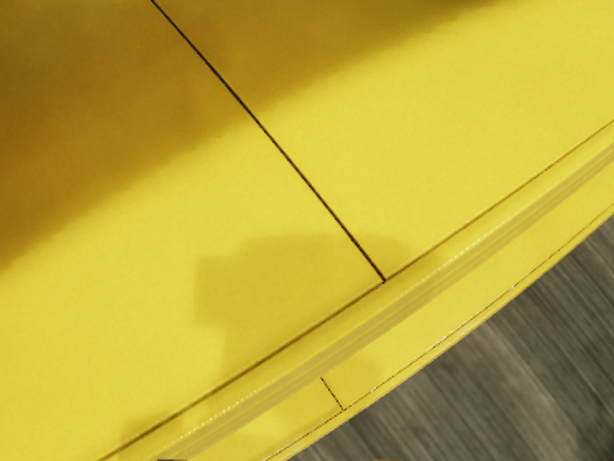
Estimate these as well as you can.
> How far does the camera sit from the spot at pixel (46, 291)? Use cm.
20.4 centimetres
> How far does the camera sit from the spot at pixel (35, 360)? Use cm.
19.0 centimetres
> How far does the camera sit from the spot at pixel (107, 345)? Use cm.
19.2 centimetres
> How far does the camera sit from the spot at pixel (150, 286)? Use cm.
20.3 centimetres
